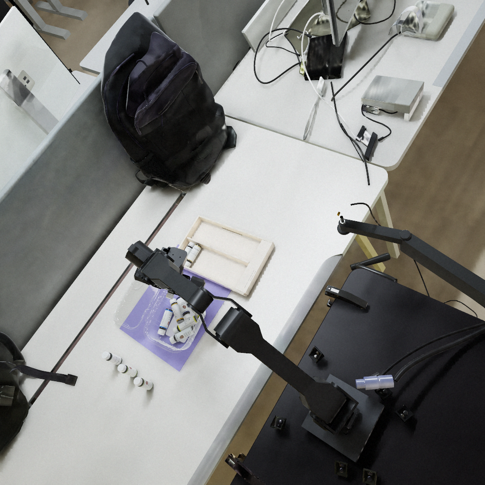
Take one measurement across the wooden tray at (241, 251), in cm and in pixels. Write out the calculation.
Real span ≈ 18.5 cm
Opposite edges: (211, 280), (234, 227)
Span in the image = sqrt((234 - 211)^2 + (280 - 227)^2) = 58 px
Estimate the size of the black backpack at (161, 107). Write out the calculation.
Real span ≈ 51.8 cm
Opposite edges: (120, 28), (200, 182)
Span in the image = sqrt((200 - 120)^2 + (182 - 28)^2) = 174 px
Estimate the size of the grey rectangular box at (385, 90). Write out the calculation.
Real span ≈ 16.1 cm
Opposite edges: (367, 87), (417, 97)
Span in the image = sqrt((417 - 367)^2 + (97 - 87)^2) = 51 px
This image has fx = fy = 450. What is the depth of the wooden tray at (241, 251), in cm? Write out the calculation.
Distance from the camera = focal length * real span / span in the image = 450 * 18.5 / 58 = 143.5 cm
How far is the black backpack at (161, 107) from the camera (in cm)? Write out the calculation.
Distance from the camera = focal length * real span / span in the image = 450 * 51.8 / 174 = 134.0 cm
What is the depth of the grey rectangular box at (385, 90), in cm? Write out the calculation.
Distance from the camera = focal length * real span / span in the image = 450 * 16.1 / 51 = 142.1 cm
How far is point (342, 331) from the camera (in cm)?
117.8
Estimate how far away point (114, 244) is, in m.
1.57
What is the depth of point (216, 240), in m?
1.45
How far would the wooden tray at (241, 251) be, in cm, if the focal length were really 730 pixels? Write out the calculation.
Distance from the camera = focal length * real span / span in the image = 730 * 18.5 / 58 = 232.8 cm
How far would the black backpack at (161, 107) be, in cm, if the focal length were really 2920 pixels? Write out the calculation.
Distance from the camera = focal length * real span / span in the image = 2920 * 51.8 / 174 = 869.3 cm
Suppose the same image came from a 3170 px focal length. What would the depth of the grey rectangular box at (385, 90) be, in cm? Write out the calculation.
Distance from the camera = focal length * real span / span in the image = 3170 * 16.1 / 51 = 1000.7 cm
